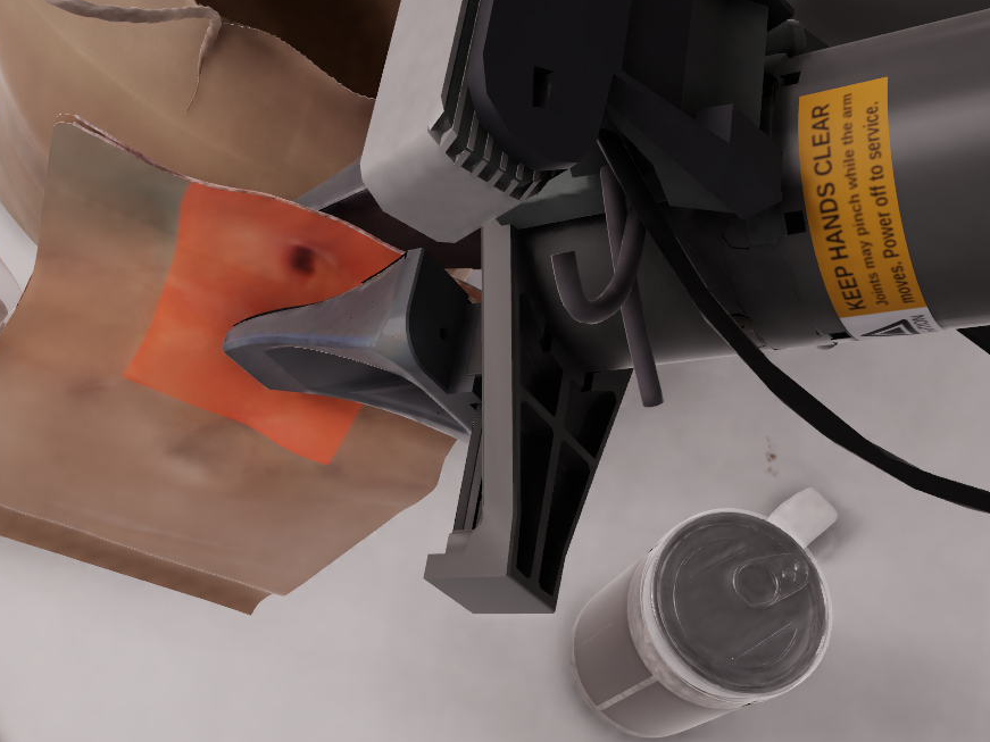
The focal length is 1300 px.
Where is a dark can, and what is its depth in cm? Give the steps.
Position in the image: (737, 635)
Edge pixels: (681, 522), (791, 688)
Apparent size = √((791 − 681)² + (688 − 522)²) = 199 px
Actual size ≈ 7.5 cm
Depth = focal length × actual size / apparent size = 1300 × 7.5 / 199 = 49.0 cm
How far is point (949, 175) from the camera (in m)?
0.22
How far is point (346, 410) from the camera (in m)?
0.35
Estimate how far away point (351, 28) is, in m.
0.64
